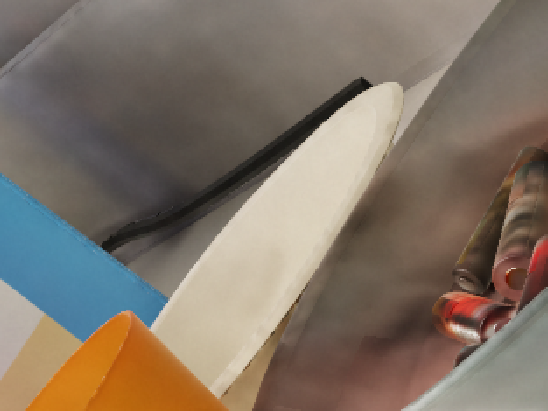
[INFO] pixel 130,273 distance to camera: 103.9 centimetres
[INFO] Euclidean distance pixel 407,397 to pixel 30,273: 24.8 centimetres
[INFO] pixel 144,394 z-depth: 78.1 centimetres
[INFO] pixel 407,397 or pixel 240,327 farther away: pixel 240,327
